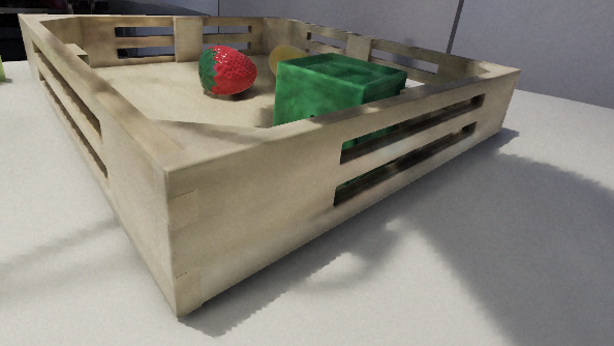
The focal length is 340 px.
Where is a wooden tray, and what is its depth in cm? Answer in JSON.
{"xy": [190, 178], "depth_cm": 9.0}
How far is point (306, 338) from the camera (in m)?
0.104
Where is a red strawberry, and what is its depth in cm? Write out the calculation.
Location: (227, 68)
Endpoints: (198, 70), (257, 70)
Size in pixels = 257 - 198 = 59 px
Physical size ≈ 4.8 cm
Distance = focal length * physical size / size in pixels = 340 * 4.8 / 59 = 27.7 cm
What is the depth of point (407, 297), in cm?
12.1
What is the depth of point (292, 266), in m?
0.129
